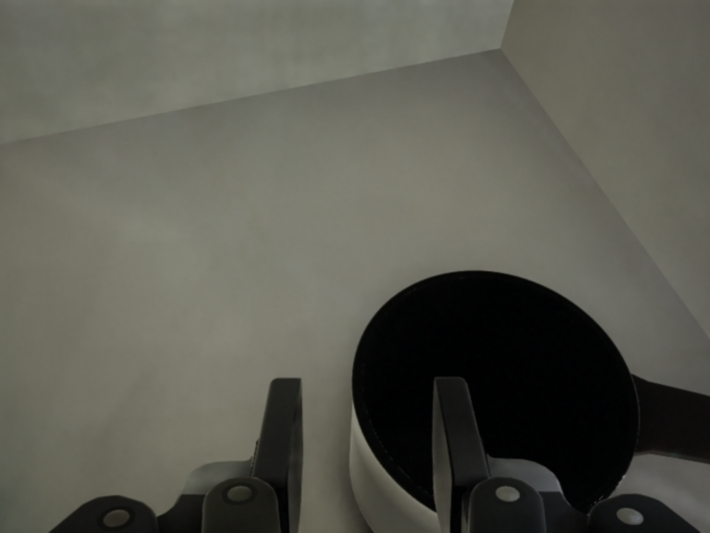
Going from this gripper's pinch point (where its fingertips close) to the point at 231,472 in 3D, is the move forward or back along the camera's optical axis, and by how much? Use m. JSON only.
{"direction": "back", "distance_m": 0.032}

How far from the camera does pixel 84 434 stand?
253 mm

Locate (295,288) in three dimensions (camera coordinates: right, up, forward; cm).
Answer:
(-2.3, -0.8, 29.3)

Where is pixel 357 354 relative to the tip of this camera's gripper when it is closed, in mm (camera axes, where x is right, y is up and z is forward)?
(-2, 9, 37)

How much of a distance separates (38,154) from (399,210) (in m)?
0.15

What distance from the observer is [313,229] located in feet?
1.02

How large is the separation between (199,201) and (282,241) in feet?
0.13

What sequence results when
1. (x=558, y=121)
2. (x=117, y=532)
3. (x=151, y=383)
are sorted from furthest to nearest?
(x=558, y=121)
(x=151, y=383)
(x=117, y=532)

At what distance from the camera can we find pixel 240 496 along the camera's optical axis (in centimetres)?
12.3

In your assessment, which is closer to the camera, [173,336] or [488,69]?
[173,336]

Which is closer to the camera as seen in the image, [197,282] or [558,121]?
[197,282]

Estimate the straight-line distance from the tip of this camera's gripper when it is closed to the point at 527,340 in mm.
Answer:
90

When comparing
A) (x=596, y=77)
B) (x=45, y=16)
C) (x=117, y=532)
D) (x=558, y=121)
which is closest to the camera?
(x=117, y=532)

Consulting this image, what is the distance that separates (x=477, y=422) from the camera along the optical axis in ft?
0.86

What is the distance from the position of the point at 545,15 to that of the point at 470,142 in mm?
66

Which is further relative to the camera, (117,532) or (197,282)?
(197,282)

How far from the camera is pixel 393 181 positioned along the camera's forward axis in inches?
12.94

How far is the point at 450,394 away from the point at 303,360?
12.4 cm

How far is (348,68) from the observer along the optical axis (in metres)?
0.36

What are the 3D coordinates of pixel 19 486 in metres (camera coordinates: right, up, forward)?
(-0.105, -0.069, 0.241)

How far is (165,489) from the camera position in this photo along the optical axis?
0.801 ft

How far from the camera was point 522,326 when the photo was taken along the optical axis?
24.0 cm

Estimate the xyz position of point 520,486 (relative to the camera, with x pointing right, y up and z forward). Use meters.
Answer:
(0.027, -0.036, 0.126)

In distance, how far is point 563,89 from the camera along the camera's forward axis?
1.131 feet

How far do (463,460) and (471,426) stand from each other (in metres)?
0.01

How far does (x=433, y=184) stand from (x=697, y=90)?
0.11 m

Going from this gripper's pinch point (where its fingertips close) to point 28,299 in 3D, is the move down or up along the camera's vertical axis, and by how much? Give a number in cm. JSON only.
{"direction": "up", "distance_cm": 2.1}
